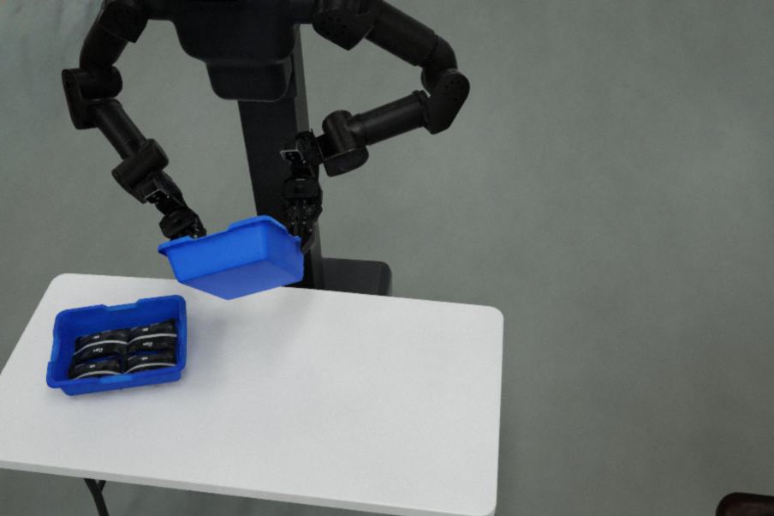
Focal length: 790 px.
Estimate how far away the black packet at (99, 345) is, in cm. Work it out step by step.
Actual size ≈ 13.7 cm
Edge pixels: (74, 350), (127, 341)
Size in pixels = √((127 − 74)² + (350 − 341)²) = 54 px
Depth = focal length × actual size ÷ size in pixels = 790 × 13.7 ÷ 54 = 200.4 cm
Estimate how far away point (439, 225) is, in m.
3.315
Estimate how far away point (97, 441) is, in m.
1.783
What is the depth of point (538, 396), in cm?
272.2
